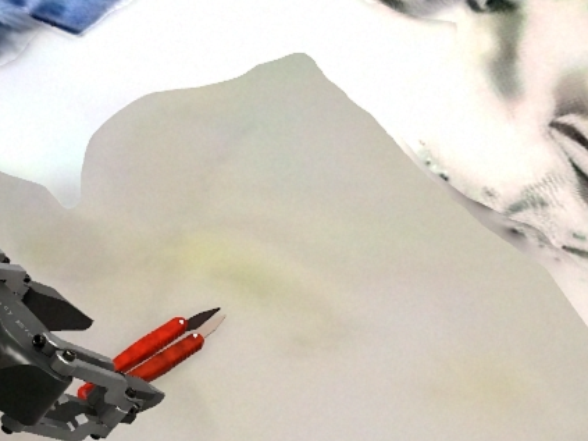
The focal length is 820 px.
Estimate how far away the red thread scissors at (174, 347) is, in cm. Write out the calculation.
True size ≈ 2.7 cm
Endpoints: (160, 327), (183, 360)
Apparent size = √((183 − 160)² + (360 − 327)²) = 40 px
Depth = focal length × true size / apparent size = 820 × 2.7 / 40 = 55.4 cm
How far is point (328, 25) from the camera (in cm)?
91.3
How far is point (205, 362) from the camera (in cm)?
51.7
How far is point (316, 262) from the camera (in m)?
0.60
